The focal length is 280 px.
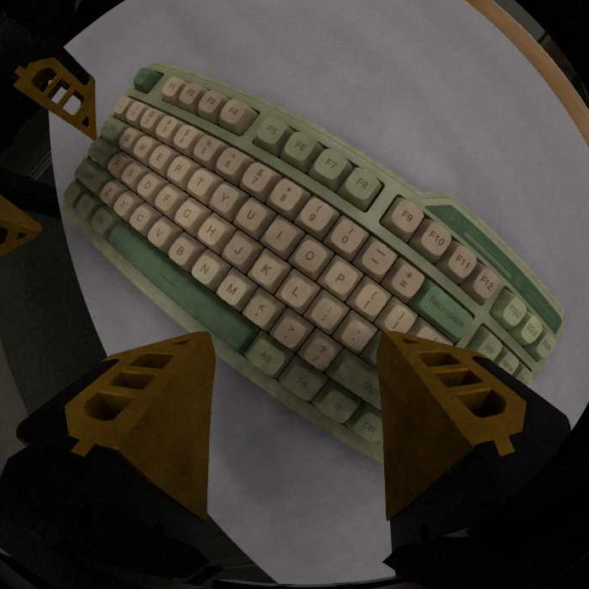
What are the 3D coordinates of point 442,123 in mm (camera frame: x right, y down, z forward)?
(111, -128, 165)

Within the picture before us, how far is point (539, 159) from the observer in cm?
15.7

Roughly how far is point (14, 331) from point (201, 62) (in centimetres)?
160.3

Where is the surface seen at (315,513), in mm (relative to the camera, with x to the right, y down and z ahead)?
(17, 173, 175)

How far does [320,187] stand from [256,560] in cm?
31.4

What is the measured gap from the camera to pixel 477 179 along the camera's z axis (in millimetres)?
163

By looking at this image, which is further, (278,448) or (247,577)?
(247,577)

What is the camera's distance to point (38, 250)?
906 mm

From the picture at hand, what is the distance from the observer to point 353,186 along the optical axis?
13.3 centimetres

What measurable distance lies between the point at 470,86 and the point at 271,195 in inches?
8.12

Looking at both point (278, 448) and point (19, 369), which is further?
point (19, 369)

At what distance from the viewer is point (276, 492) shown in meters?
0.178

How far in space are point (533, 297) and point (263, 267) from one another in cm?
16.5

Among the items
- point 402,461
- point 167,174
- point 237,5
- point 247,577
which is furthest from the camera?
point 247,577

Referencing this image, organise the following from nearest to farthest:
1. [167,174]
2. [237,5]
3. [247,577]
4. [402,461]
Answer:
[402,461] < [167,174] < [237,5] < [247,577]

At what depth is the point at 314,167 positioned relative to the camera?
0.443 feet

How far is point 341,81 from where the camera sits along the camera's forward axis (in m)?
0.170

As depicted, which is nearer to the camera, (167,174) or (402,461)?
(402,461)

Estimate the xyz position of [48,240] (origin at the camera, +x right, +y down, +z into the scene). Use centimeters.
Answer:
(-109.1, -24.1, 89.9)

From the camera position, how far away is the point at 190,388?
73 mm

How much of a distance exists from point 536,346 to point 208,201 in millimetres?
216

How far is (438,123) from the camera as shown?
0.165 meters

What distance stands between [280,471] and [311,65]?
1.015ft
